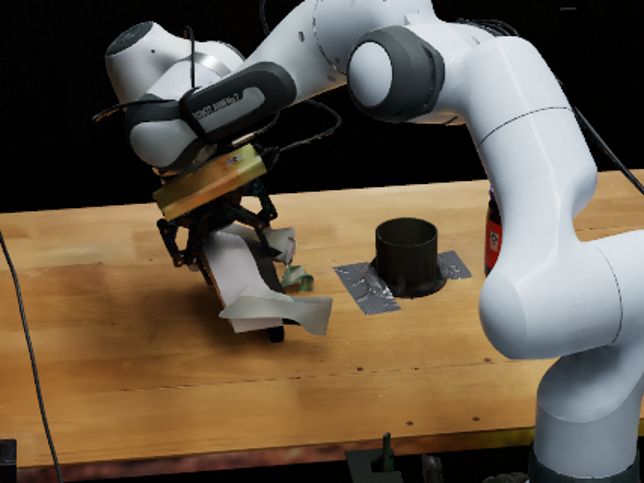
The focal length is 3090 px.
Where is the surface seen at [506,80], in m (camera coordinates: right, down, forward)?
(0.194, -0.169, 3.260)

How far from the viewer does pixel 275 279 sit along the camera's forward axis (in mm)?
3828

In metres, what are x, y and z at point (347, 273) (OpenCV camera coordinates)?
(0.033, 0.042, 3.988)

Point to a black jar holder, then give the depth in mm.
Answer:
[409,278], 3938 mm

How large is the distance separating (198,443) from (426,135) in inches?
37.86

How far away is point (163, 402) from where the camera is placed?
372.5 cm

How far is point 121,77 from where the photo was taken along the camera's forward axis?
3692 mm

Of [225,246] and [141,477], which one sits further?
[141,477]

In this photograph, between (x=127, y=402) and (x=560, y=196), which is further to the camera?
(x=127, y=402)

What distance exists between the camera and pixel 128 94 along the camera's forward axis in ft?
12.14

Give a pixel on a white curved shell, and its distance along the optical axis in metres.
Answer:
(245, 295), 3.777 metres

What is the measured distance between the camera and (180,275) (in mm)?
3979

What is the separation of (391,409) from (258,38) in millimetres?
770

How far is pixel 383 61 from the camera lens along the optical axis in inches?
130.03

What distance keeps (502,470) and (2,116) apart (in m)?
1.00

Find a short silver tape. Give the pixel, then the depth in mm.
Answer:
[447, 264], 4010 mm

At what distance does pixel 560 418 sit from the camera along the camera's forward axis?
3252 mm

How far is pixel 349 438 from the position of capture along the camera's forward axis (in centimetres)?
366.3

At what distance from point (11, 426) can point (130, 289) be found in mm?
340

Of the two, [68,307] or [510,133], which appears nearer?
[510,133]
